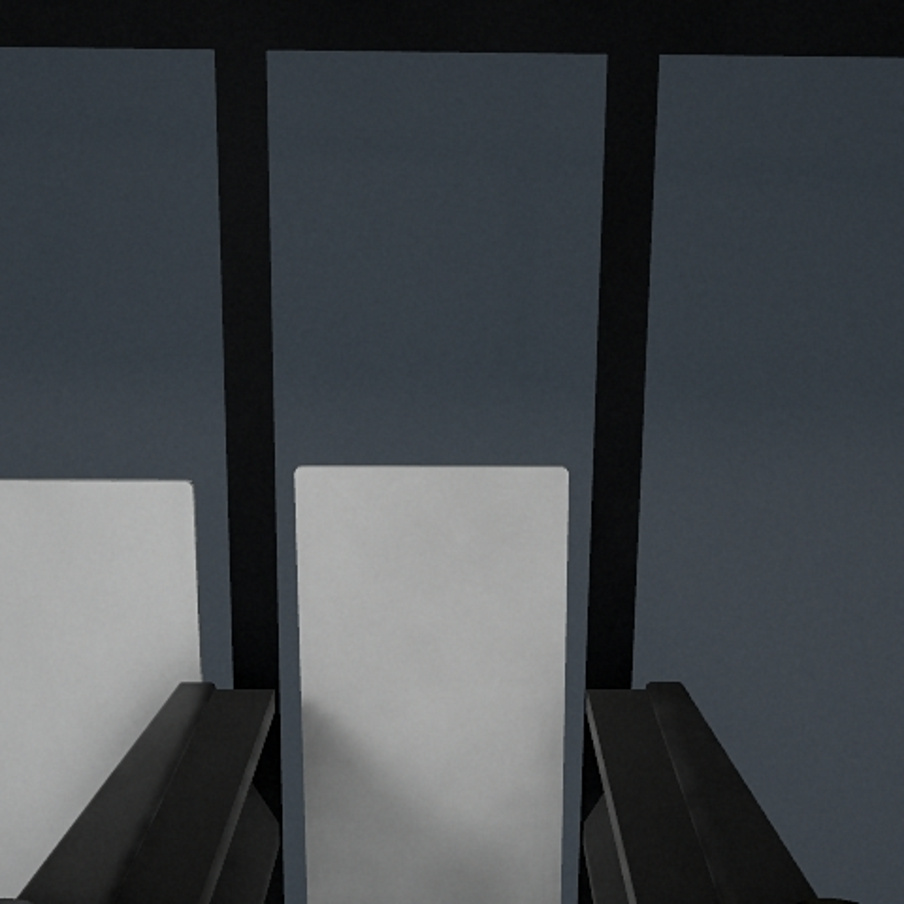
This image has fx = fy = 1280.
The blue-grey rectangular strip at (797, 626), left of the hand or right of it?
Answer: I'd say right.
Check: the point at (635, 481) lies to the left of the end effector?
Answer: No
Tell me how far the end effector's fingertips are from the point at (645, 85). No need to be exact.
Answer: I estimate 3 inches.
